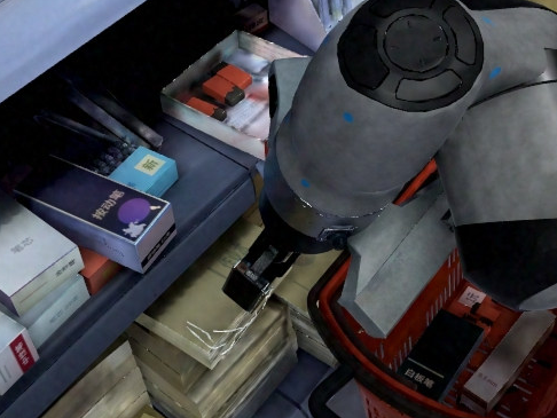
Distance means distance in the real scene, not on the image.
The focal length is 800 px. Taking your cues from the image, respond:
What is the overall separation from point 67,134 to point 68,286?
204 millimetres

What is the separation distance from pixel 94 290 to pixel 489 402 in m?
0.650

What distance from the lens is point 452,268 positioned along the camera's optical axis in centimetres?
123.9

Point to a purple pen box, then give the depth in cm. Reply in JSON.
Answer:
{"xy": [62, 192], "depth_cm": 68.5}

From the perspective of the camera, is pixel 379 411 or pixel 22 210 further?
pixel 379 411

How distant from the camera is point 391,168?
433mm

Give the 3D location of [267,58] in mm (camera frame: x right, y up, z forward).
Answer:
(-12, 166, 901)

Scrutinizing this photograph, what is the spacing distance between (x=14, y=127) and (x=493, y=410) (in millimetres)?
754

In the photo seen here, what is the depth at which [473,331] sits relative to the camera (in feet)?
3.925

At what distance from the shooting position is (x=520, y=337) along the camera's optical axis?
1174 millimetres

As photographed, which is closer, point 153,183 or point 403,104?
point 403,104

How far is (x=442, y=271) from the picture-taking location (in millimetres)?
1215

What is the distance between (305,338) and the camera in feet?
3.629

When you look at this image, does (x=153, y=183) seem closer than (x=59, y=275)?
No

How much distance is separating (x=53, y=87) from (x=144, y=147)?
0.534 feet

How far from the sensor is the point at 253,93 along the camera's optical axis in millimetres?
864

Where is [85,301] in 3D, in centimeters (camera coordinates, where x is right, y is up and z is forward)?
(-16.6, -8.0, 68.6)

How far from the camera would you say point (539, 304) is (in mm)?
446
